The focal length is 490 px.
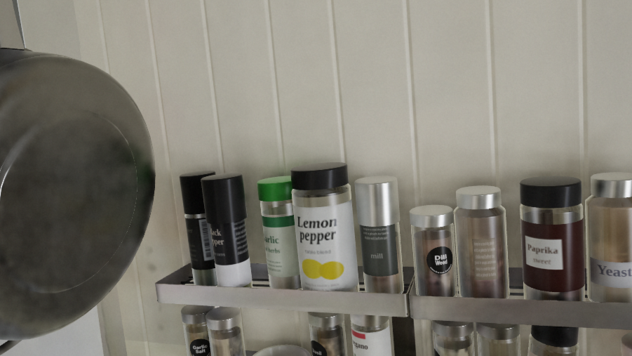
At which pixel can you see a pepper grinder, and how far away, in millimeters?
(231,225), 558 millimeters

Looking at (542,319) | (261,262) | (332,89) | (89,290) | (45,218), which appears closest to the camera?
(45,218)

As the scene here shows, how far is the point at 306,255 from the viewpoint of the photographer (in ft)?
1.74

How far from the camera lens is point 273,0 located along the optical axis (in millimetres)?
582

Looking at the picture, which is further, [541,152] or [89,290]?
[541,152]

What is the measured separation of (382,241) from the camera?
524mm

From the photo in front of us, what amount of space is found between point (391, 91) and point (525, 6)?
15.7cm

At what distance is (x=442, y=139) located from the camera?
1.796 ft

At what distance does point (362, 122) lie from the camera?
573 mm

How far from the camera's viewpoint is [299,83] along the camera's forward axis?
589 millimetres

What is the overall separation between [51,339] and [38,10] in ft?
1.50

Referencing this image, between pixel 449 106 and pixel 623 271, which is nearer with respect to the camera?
pixel 623 271

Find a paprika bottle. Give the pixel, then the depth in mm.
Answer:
[546, 255], 455 mm

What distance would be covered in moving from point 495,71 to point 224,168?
346 mm

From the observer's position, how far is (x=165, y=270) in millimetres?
698

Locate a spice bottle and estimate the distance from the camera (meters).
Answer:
(480, 211), 0.482 meters

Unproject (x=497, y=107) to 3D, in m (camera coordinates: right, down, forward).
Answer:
(0.191, -0.075, 0.525)

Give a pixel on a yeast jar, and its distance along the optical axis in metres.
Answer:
(614, 248), 0.449 metres

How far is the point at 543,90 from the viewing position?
50.8cm

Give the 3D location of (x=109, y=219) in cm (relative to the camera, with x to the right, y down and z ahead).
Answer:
(-18.5, 3.7, 43.5)

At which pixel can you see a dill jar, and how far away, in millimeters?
(427, 222), 497 millimeters

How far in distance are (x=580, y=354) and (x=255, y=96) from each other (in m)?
0.47
